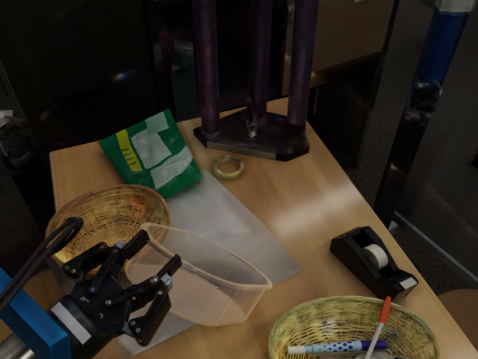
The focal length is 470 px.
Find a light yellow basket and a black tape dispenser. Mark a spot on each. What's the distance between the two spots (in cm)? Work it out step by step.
Light yellow basket: pixel (290, 318), depth: about 70.4 cm
Black tape dispenser: pixel (358, 255), depth: about 76.9 cm
Difference across the image: about 15.2 cm
Depth difference = 76.9 - 70.4 = 6.5 cm
Straight-line distance = sqrt(difference across the image^2 + depth difference^2) = sqrt(15.2^2 + 6.5^2) = 16.5 cm
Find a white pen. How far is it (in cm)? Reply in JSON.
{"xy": [387, 303], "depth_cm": 69.1}
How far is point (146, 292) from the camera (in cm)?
52.6
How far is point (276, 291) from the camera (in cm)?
79.6
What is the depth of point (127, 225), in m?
0.909
